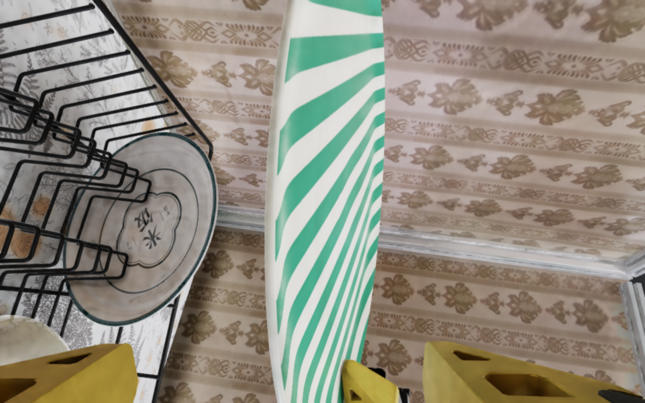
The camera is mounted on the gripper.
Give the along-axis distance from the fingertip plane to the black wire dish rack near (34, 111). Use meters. 0.196m
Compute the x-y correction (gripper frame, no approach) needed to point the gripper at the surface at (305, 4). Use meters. 0.005m right / 0.082m up
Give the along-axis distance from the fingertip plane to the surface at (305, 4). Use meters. 0.048m
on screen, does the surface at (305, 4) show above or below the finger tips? above
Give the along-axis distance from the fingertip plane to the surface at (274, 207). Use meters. 0.009m
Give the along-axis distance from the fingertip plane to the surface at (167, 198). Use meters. 0.316m
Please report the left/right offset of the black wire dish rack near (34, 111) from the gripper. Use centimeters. 18.4cm left
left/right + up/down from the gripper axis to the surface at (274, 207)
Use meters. 0.001m left / 0.035m up
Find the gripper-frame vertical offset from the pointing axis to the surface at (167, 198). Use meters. 0.067m down
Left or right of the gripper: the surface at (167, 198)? left
